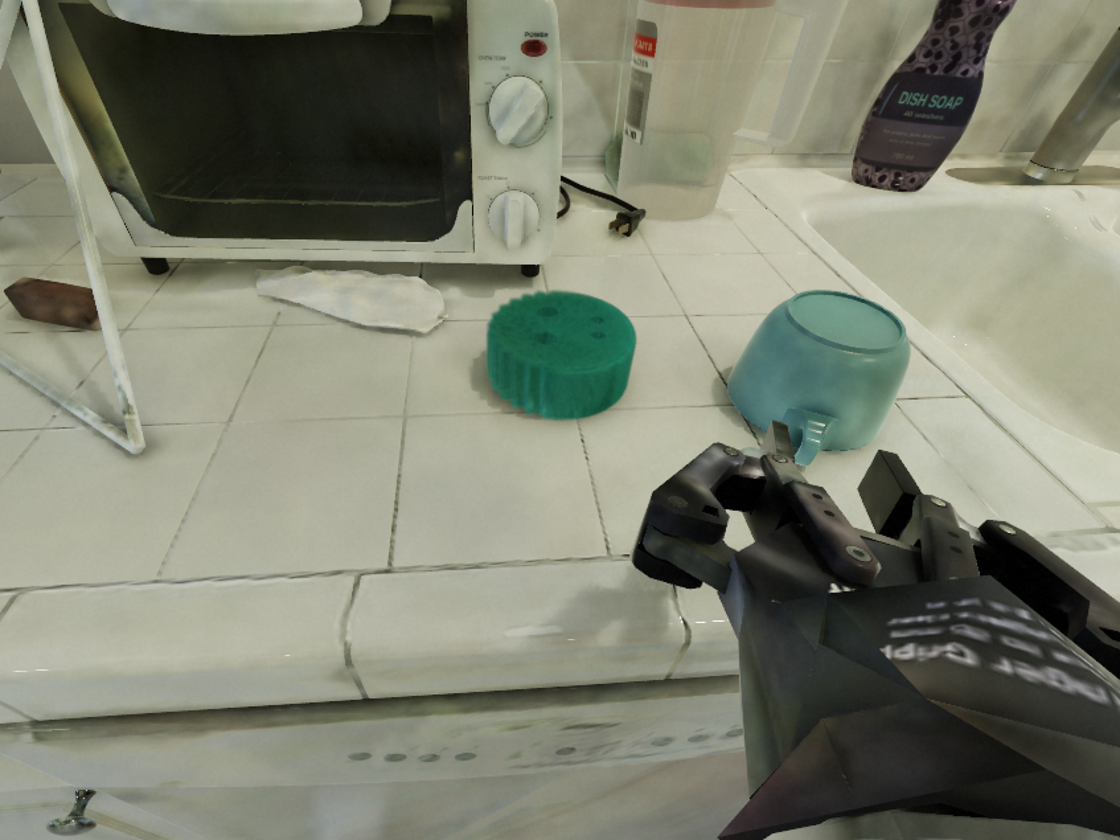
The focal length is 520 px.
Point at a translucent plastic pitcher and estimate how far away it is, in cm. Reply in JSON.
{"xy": [697, 41], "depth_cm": 46.1}
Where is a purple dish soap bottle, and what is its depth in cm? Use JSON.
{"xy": [910, 97], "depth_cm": 58.5}
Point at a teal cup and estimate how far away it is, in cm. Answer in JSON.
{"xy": [827, 400], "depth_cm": 30.3}
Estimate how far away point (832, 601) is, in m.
0.11
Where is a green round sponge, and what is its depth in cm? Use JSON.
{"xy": [550, 377], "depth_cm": 31.3}
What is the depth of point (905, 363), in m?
0.30
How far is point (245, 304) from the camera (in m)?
0.43
